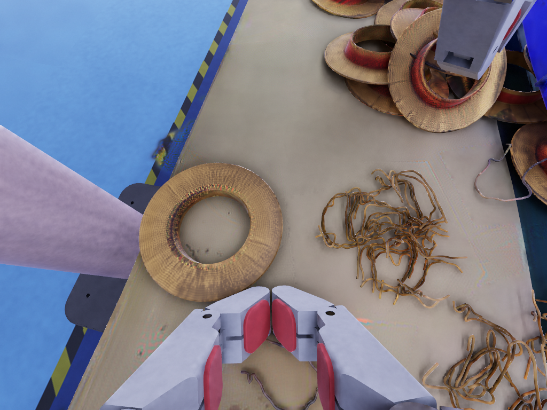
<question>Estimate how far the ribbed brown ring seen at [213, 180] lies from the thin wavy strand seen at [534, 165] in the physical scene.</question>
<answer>331 millimeters.</answer>
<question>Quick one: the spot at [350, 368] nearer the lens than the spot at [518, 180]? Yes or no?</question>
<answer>Yes.</answer>
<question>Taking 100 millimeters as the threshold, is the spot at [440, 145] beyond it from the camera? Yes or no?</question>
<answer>Yes.</answer>
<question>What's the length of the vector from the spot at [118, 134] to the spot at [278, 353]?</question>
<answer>1444 millimeters.</answer>
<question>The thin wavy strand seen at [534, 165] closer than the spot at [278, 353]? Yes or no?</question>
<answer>No.</answer>
